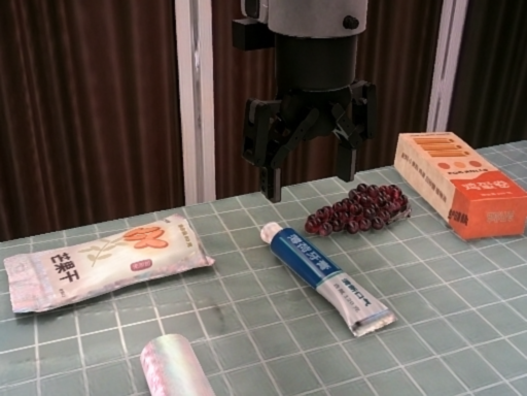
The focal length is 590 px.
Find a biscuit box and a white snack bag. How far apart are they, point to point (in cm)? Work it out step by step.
Biscuit box: pixel (438, 175), depth ≈ 77.7 cm
White snack bag: pixel (80, 279), depth ≈ 61.1 cm
Gap in the image plane ≈ 43.4 cm
Depth gap = 77.7 - 61.1 = 16.6 cm
Distance = √(gap in the image plane² + depth gap²) = √(43.4² + 16.6²) = 46.5 cm
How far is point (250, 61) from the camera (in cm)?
94.8
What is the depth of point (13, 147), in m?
0.902
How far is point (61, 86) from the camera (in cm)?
87.0
